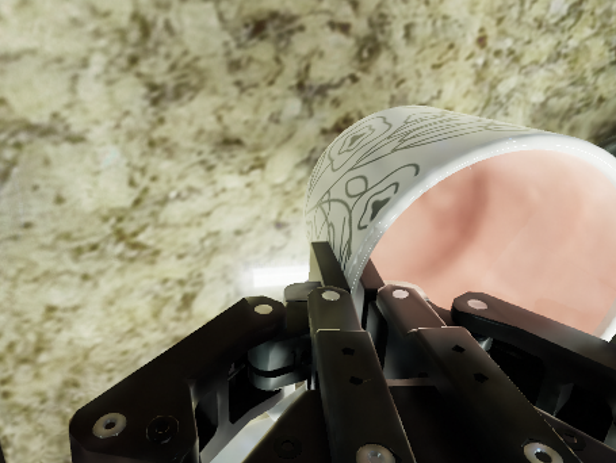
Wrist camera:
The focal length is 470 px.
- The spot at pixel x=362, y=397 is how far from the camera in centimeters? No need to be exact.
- 8 centimetres
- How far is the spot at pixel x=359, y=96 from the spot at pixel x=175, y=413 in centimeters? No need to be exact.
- 24 centimetres
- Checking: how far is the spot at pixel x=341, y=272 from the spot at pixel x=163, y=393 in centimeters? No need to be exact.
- 7 centimetres
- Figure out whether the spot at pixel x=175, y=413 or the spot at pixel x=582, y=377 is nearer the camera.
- the spot at pixel x=175, y=413
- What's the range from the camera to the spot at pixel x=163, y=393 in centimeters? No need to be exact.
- 9 centimetres
